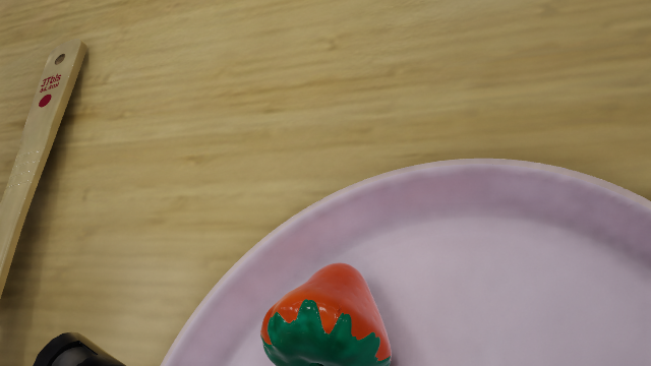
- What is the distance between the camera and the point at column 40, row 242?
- About 42.5 cm
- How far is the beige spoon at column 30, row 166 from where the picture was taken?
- About 43.5 cm
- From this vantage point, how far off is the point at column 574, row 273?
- About 26.8 cm
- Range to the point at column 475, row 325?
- About 27.7 cm
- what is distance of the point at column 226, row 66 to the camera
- About 41.8 cm
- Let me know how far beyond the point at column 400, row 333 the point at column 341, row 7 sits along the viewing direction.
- About 10.6 cm
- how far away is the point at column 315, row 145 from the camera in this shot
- About 35.9 cm
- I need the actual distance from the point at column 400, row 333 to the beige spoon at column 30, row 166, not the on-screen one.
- About 25.4 cm
